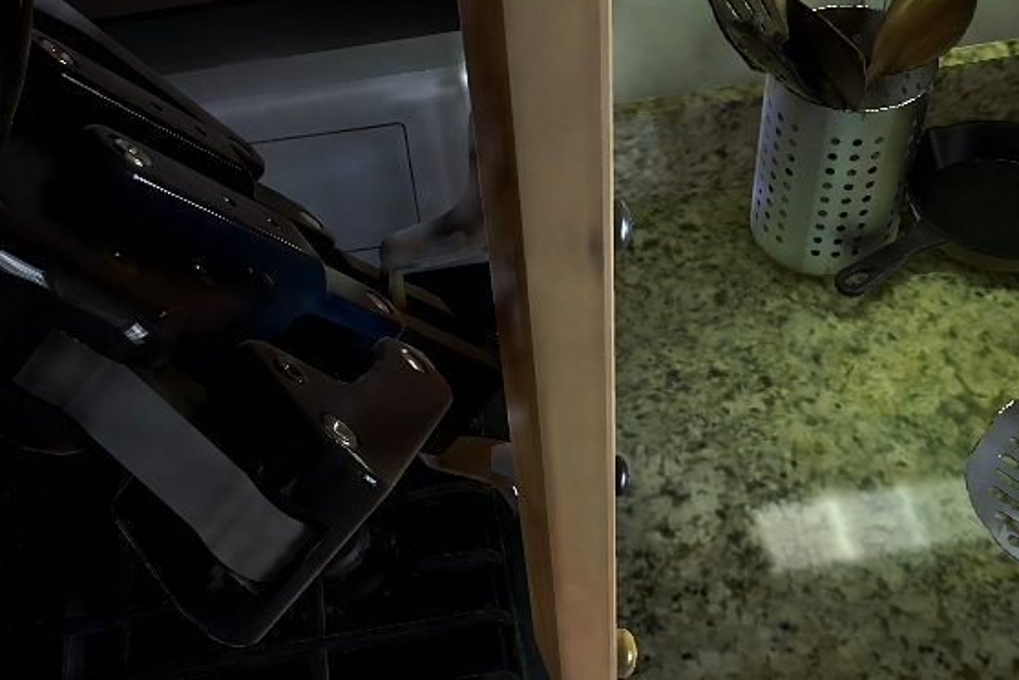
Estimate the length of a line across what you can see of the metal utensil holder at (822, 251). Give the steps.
Actual span ≈ 11.5 cm
Opposite edges: (757, 154), (910, 171)
Span in pixels = √((910 - 757)² + (171 - 154)²) = 154 px
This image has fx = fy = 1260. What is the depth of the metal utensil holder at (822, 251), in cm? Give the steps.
Distance from the camera = focal length · actual span / span in pixels = 1260 · 11.5 / 154 = 94.1 cm
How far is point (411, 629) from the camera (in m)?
0.832
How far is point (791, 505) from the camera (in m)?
0.893
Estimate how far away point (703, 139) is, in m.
1.049
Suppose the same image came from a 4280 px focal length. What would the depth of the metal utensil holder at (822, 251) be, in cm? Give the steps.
Distance from the camera = focal length · actual span / span in pixels = 4280 · 11.5 / 154 = 319.6 cm
